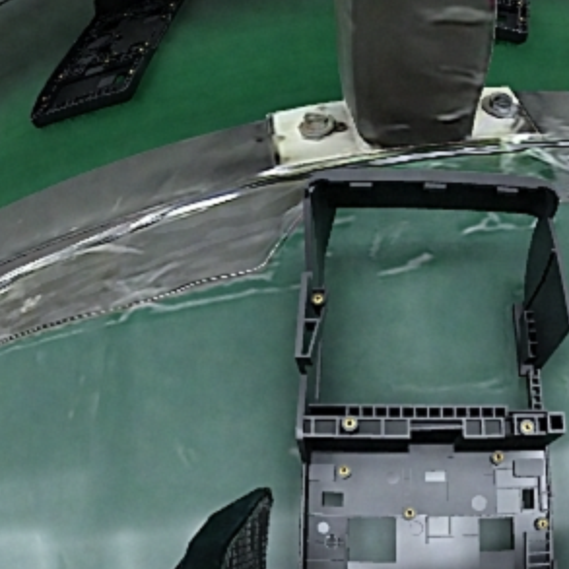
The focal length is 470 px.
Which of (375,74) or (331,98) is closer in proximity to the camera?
(375,74)

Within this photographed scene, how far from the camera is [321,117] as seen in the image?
8.10 inches

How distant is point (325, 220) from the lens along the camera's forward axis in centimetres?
15.2

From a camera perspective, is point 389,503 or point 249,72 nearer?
point 389,503

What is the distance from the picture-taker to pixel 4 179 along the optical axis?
262mm

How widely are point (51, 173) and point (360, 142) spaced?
17.3 centimetres

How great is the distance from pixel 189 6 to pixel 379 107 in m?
0.24

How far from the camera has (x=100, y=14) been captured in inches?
13.36

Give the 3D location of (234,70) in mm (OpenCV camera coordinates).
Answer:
(-34, -125, 262)

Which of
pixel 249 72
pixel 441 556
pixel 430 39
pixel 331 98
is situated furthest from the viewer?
pixel 249 72

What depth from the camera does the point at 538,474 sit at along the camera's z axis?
116 millimetres

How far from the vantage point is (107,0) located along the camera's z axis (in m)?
0.33

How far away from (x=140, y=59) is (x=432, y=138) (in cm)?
19.5

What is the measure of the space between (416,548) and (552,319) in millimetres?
79

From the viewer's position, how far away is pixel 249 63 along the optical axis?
26.3 cm

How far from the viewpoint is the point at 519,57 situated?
0.23 metres

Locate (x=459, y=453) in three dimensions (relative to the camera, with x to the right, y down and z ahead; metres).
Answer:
(0.051, 0.049, 0.127)
